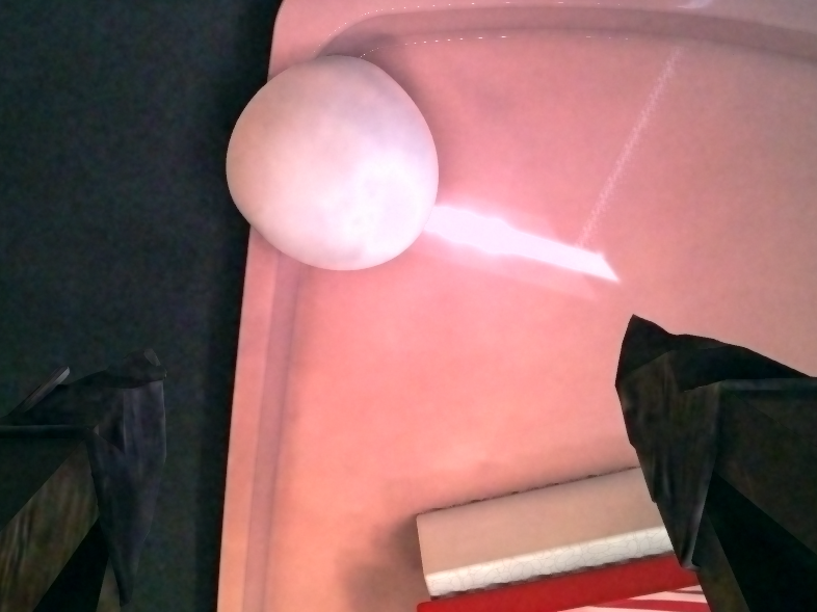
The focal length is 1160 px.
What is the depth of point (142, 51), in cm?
21.8
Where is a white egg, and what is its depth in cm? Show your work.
Pixel: (299, 178)
Endpoints: (259, 89), (412, 242)
Apparent size = √((412 - 259)² + (242 - 89)²) = 216 px
Actual size ≈ 3.8 cm
Depth = focal length × actual size / apparent size = 1160 × 3.8 / 216 = 20.4 cm
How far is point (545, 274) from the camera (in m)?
0.244
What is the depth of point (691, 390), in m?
0.121
